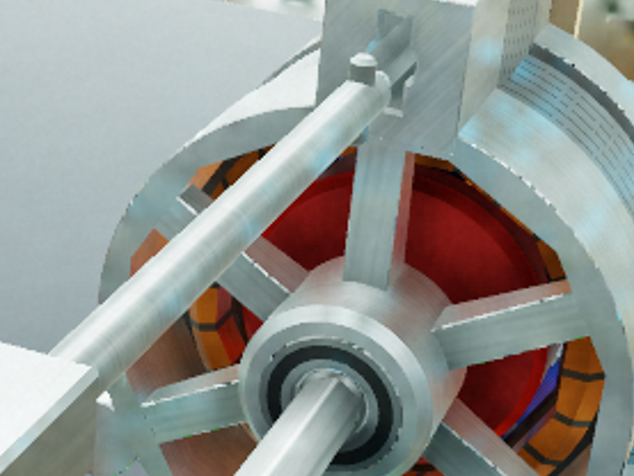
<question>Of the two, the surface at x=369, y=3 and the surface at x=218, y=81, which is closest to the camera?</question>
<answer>the surface at x=369, y=3</answer>
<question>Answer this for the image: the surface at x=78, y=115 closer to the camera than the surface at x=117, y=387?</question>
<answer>no</answer>
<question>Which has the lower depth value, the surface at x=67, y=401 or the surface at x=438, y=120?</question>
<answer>the surface at x=67, y=401</answer>
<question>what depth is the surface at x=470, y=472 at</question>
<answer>309 millimeters</answer>
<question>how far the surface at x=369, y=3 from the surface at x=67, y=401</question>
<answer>125 millimeters</answer>
